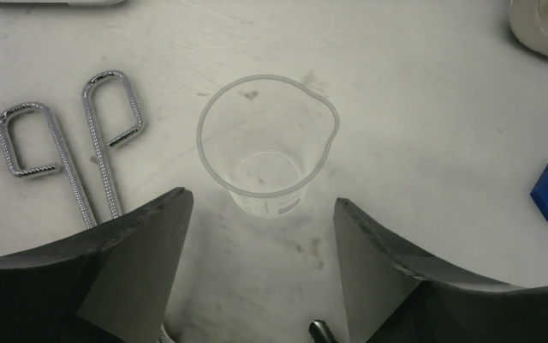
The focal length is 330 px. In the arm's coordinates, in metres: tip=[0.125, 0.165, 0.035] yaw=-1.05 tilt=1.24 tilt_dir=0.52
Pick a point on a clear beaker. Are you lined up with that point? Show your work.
Clear beaker: pixel (260, 147)
Spot straight below the gripper: (264, 205)
Gap right in the image ≈ -0.004 m
Gap up in the image ≈ 0.032 m
Image right, in the arm's axes = (cos(yaw), sin(yaw)) = (cos(-1.05), sin(-1.05)) = (0.498, -0.867)
Image up, in the arm's axes = (-sin(yaw), cos(yaw)) = (0.867, 0.498)
Move = gap right × image right + gap up × image up = -0.004 × (0.498, -0.867) + 0.032 × (0.867, 0.498) = (0.026, 0.019) m
Goal = tip + move = (0.125, 0.165) + (0.026, 0.019) = (0.151, 0.184) m
Distance to move = √(0.026² + 0.019²) = 0.032 m
Lined up (within 0.02 m)? 0.032 ≥ 0.02, so no
